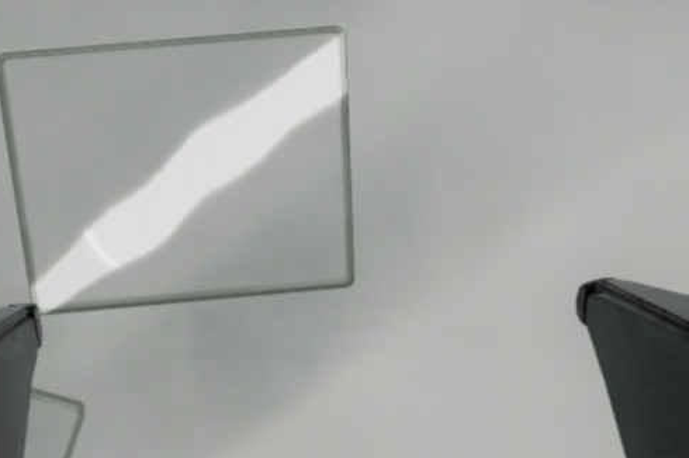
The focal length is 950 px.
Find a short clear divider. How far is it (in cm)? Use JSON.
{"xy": [121, 187], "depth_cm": 14.2}
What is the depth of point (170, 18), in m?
0.136
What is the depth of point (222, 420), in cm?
15.8
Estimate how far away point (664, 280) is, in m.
0.155
